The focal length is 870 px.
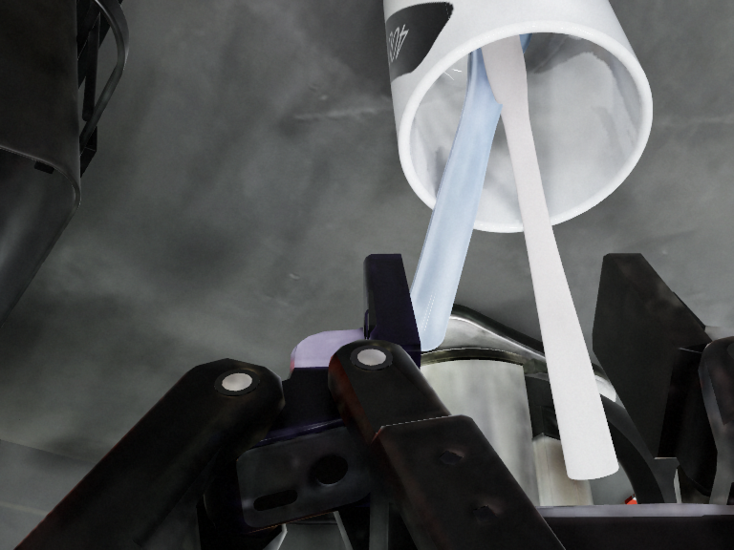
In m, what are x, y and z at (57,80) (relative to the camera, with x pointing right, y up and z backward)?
(-0.092, 0.058, -0.259)

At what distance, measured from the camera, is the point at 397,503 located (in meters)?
0.093

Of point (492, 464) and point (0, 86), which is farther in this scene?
point (0, 86)

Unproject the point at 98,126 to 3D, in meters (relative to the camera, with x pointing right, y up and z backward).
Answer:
(-0.127, 0.070, -0.411)

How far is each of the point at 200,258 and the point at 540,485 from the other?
221mm

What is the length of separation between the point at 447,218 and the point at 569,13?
8.3 centimetres

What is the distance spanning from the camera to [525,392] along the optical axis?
501 millimetres

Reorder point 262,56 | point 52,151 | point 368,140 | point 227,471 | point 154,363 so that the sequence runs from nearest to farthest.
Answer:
point 227,471
point 52,151
point 262,56
point 368,140
point 154,363

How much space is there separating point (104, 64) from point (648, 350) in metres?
0.314

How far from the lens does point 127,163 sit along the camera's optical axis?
0.428 m

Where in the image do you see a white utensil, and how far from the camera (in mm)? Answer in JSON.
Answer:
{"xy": [569, 394], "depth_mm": 314}

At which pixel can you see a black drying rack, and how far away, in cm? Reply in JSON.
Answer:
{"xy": [115, 14], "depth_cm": 23.7}

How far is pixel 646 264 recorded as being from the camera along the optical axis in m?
0.157

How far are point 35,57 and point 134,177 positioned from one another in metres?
0.177

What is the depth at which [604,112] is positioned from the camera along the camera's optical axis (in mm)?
329

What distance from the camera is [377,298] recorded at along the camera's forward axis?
0.470 ft

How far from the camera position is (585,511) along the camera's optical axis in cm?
9.6

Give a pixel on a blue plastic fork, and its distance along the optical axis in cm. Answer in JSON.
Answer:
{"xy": [473, 141], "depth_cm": 32.5}

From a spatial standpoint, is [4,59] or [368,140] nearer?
[4,59]

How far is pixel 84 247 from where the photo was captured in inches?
18.36
